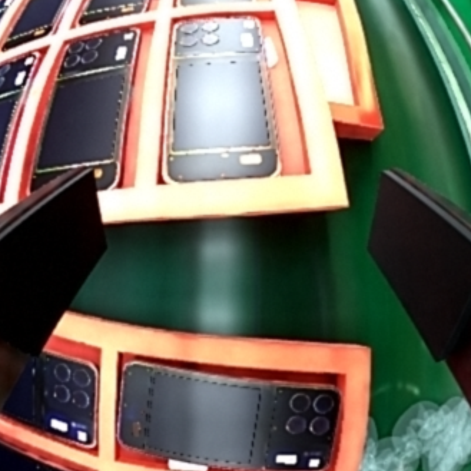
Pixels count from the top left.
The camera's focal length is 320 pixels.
- how far up or down should you move the gripper, in its own frame, to line up on the surface at 295,311? Measure in centimeters.
- 13.2cm down
- How far is the surface at 105,66 from the fingertips, broken down into sideways, up-down and forward-back? Measure in centimeters.
- 11.1cm to the left, 5.9cm up, 16.9cm forward
- In this picture, the surface at 295,311 is left of the gripper or right?
- right
- From the camera, how far is the surface at 295,311? Measure in centimeters.
- 24.6cm
